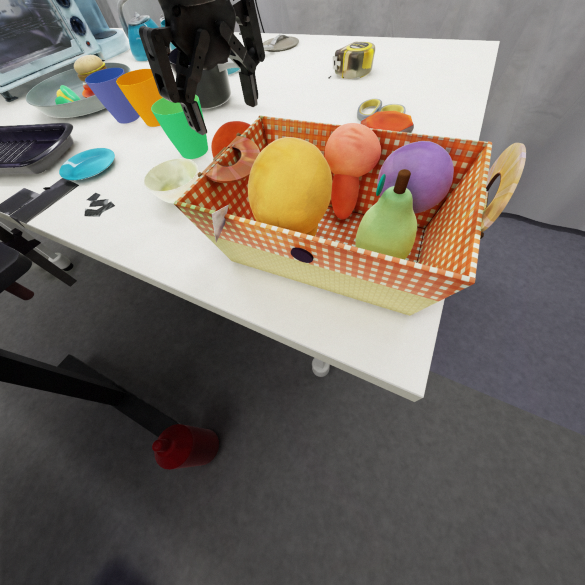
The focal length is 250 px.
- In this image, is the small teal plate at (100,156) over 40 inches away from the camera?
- No
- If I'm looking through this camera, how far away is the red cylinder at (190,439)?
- About 28.1 inches from the camera.
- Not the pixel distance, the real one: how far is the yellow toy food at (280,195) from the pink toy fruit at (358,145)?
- Best guess: 4.4 inches.
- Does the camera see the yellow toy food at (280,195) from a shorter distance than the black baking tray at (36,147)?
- Yes
